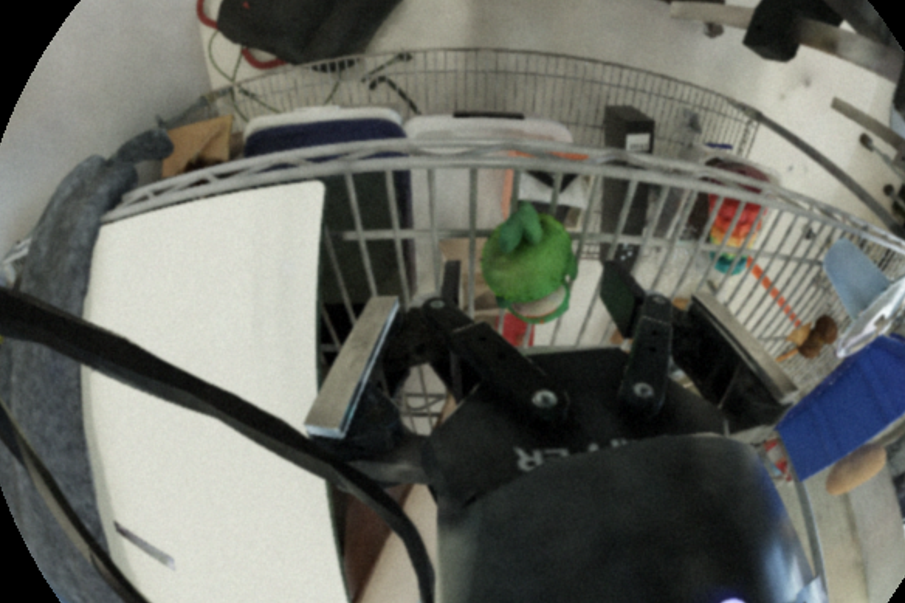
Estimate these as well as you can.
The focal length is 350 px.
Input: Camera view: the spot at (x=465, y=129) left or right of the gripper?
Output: left
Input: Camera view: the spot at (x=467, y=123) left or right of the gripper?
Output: left
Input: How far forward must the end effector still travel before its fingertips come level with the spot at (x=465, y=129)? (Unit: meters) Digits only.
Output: 0.446
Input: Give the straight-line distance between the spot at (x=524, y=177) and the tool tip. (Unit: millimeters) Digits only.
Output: 421
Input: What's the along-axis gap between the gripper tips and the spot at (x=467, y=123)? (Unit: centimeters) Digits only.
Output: 43.4
